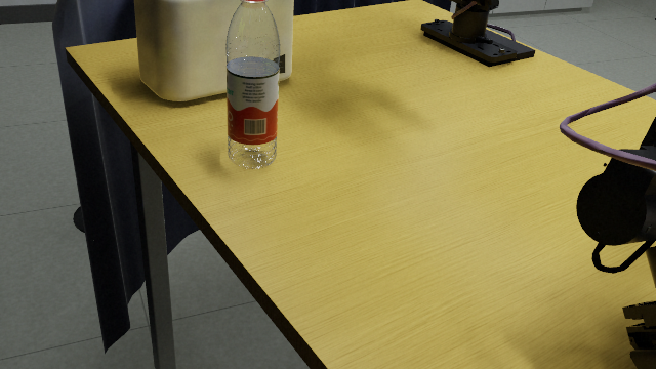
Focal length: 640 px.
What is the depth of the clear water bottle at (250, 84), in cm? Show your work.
Physical span ~ 6.0 cm
Edge pixels: (226, 84), (278, 84)
Span in pixels = 278 - 226 = 52 px
Distance from the camera = focal length * physical span / span in pixels = 640 * 6.0 / 52 = 73.8 cm
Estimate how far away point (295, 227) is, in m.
0.70
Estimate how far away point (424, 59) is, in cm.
115.8
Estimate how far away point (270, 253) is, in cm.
65.7
